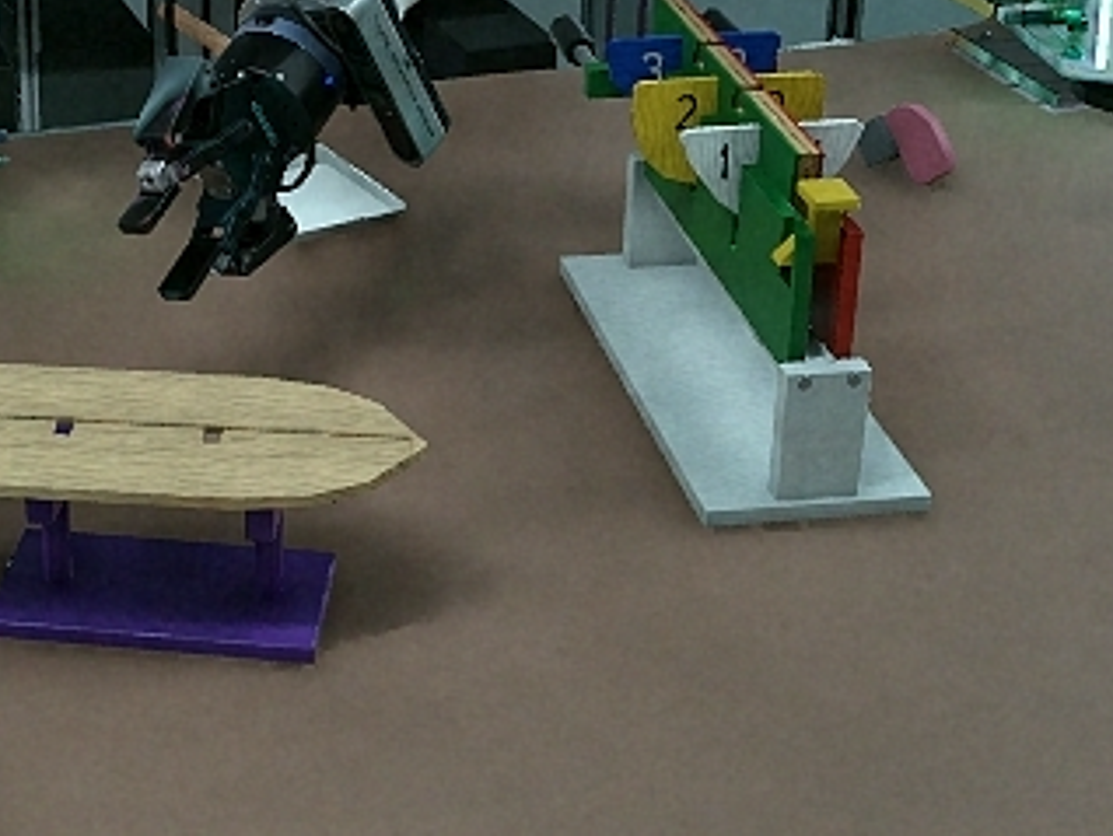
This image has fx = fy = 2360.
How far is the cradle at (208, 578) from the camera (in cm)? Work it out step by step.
Actual span ~ 16.9 cm
Edges: (10, 562), (328, 588)
Apparent span = sqrt((328 - 10)**2 + (588 - 562)**2) = 319 px
Distance = focal length * actual span / apparent span = 2360 * 16.9 / 319 = 125.0 cm
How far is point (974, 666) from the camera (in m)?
1.18
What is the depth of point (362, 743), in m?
1.12
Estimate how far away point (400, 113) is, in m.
1.36
